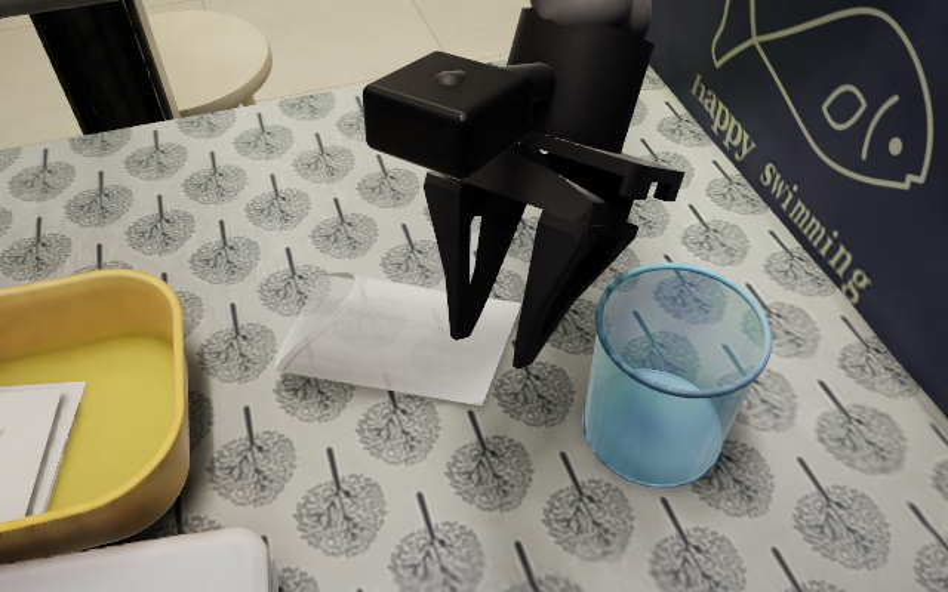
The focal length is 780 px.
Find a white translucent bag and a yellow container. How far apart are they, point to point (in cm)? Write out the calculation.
White translucent bag: pixel (388, 323), depth ≈ 45.2 cm
Yellow container: pixel (99, 478), depth ≈ 45.1 cm
Gap in the image plane ≈ 19.0 cm
Depth gap = 45.2 − 45.1 = 0.1 cm
Distance = √(gap in the image plane² + depth gap²) = √(19.0² + 0.1²) = 19.0 cm
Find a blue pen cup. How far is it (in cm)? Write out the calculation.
Position in the image: (689, 370)
Opposite edges: (610, 470), (714, 272)
Size in the image = √((714 − 610)² + (470 − 272)²) = 224 px
Physical size ≈ 12.8 cm
Depth = focal length × physical size ÷ size in the image = 780 × 12.8 ÷ 224 = 44.6 cm
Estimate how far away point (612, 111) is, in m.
0.307
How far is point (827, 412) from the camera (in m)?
0.484
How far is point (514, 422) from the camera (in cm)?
47.9
